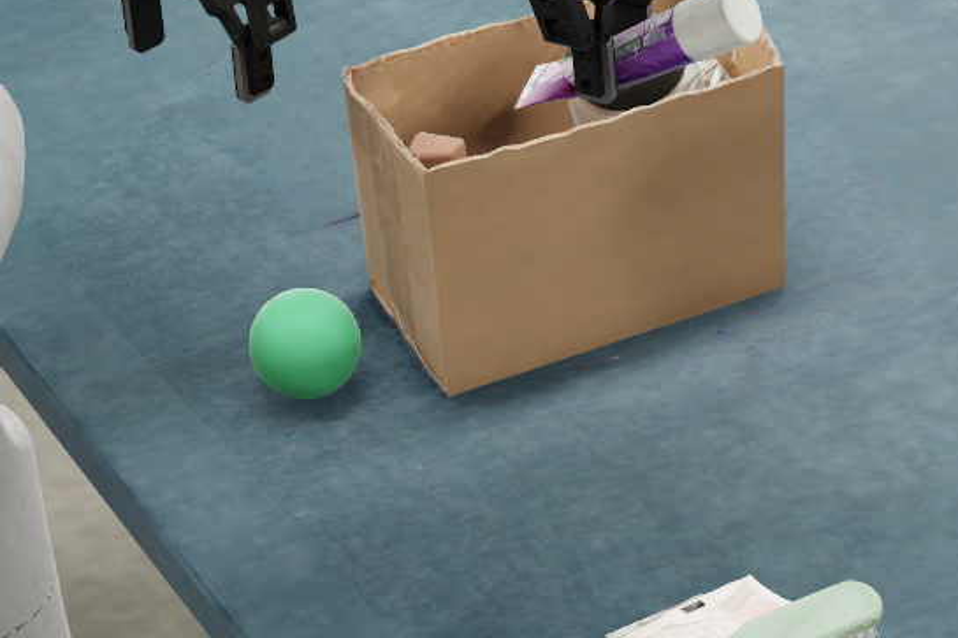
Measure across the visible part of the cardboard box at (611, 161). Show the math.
Real size ≈ 26.2 cm
Endpoints: (364, 242), (783, 106)
Size in the image = √((783 - 364)² + (242 - 106)²) = 441 px
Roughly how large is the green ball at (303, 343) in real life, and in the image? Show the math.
Real size ≈ 6.3 cm
Endpoints: (249, 343), (360, 343)
Size in the image = 360 - 249 = 111 px
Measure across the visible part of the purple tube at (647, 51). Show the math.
Real size ≈ 2.9 cm
Endpoints: (637, 24), (657, 76)
Size in the image = √((657 - 637)² + (76 - 24)²) = 56 px
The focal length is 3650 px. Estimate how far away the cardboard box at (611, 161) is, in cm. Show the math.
Distance = focal length × real size / size in the image = 3650 × 26.2 / 441 = 216.8 cm
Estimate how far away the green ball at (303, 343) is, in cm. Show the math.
Distance = focal length × real size / size in the image = 3650 × 6.3 / 111 = 207.2 cm
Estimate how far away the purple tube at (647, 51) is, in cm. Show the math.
Distance = focal length × real size / size in the image = 3650 × 2.9 / 56 = 189.0 cm
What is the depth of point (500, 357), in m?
2.12
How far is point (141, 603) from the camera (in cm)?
318.9
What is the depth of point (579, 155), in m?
2.07
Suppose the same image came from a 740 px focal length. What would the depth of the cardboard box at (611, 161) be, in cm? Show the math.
Distance = focal length × real size / size in the image = 740 × 26.2 / 441 = 44.0 cm
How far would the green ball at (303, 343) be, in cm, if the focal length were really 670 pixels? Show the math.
Distance = focal length × real size / size in the image = 670 × 6.3 / 111 = 38.0 cm
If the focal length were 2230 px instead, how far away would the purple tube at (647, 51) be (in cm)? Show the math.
Distance = focal length × real size / size in the image = 2230 × 2.9 / 56 = 115.5 cm
